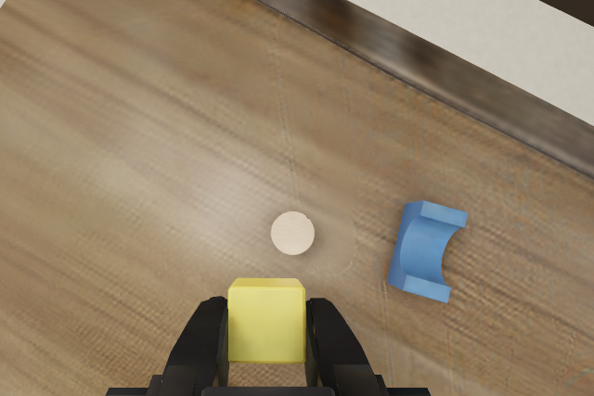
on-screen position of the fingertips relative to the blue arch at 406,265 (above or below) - Below
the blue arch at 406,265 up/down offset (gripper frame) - Down by 27 millimeters
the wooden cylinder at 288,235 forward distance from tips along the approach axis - 79 millimeters
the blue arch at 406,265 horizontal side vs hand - Right
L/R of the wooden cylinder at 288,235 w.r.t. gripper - Right
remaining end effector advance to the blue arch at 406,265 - 81 millimeters
